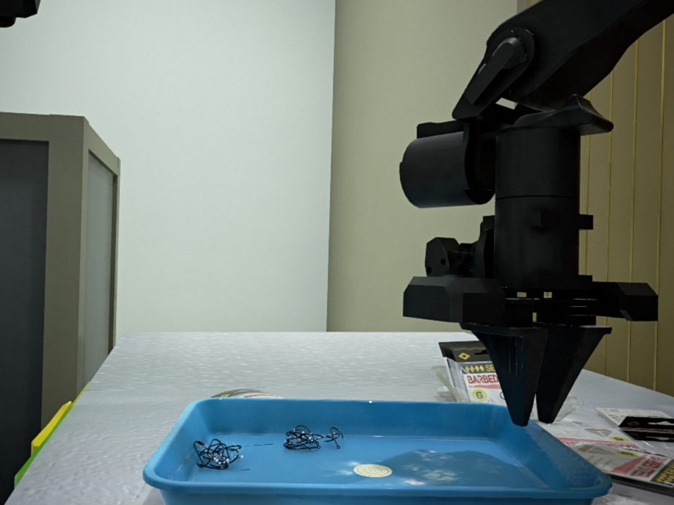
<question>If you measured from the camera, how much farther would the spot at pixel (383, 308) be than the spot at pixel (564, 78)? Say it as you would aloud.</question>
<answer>One hundred seventy-eight centimetres.</answer>
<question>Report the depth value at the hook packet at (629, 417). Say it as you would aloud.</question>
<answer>Fifty-nine centimetres.</answer>
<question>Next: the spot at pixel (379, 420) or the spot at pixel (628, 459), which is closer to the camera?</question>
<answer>The spot at pixel (628, 459).</answer>
